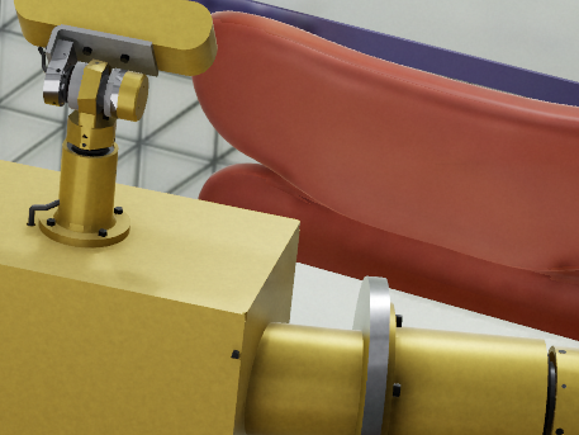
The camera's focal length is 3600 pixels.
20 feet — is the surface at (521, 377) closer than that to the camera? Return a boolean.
True
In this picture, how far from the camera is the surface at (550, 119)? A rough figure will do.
13 feet.
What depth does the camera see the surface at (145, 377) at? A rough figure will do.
9 feet.
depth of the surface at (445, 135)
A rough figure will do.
13 feet.
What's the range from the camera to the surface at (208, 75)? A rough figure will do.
14 feet.
